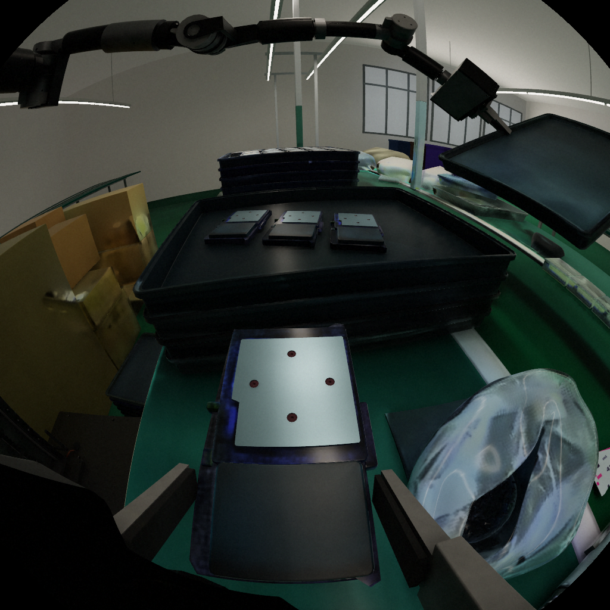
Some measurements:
The range from the camera to the black tray at [538, 177] is 260 millimetres.
Going straight from the black tray at [538, 177] to the housing at [305, 410] covers 457 millimetres.
Ranking pixel [228, 487] and the housing at [305, 410] by depth, the farther comes out as the housing at [305, 410].
The camera sees pixel [338, 189] at a depth of 479 millimetres.
From where the picture was taken, pixel [283, 316] is about 235 millimetres away.
